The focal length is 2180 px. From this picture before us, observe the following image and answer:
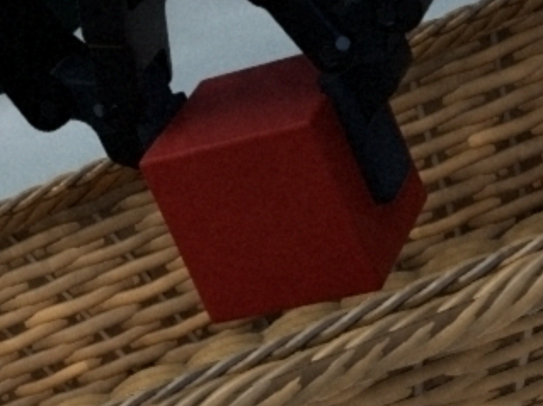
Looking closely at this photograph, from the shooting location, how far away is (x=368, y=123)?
544mm

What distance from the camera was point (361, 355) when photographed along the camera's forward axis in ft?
1.536

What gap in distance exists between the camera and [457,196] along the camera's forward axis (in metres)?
0.637

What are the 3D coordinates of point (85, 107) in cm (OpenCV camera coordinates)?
(-4.8, -2.5, 56.6)

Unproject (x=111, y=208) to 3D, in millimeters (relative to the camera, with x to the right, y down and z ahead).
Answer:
(-48, 2, 657)

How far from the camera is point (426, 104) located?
64.1cm

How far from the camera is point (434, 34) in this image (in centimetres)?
63.3

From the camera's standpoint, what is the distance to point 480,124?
25.08 inches

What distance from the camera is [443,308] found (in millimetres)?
466

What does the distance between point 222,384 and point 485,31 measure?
198 mm

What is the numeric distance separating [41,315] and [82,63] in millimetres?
114

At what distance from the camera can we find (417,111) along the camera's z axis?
2.100 ft

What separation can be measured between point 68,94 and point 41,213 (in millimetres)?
101
